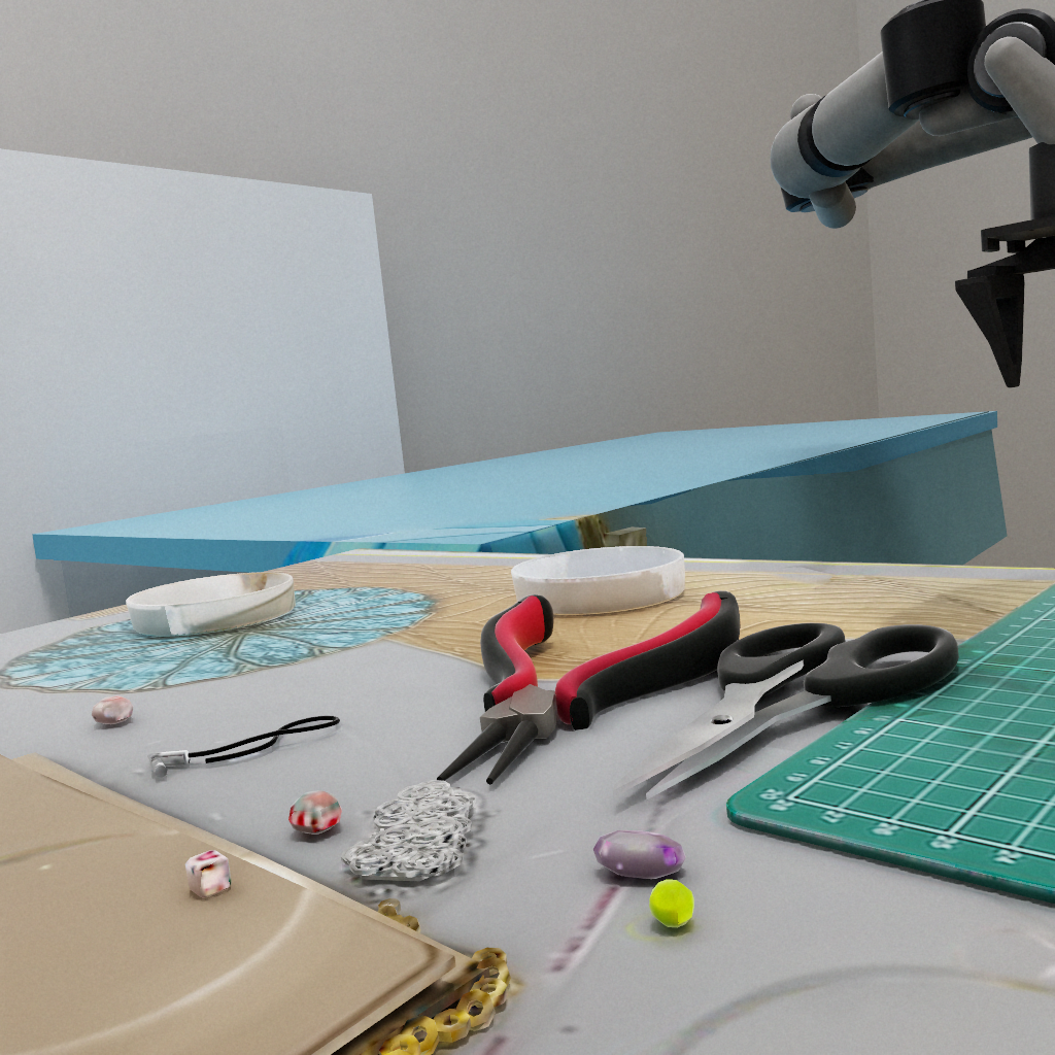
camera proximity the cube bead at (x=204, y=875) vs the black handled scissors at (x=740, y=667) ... the cube bead
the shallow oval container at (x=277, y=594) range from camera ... 42.7cm
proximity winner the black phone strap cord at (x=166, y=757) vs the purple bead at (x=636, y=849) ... the purple bead
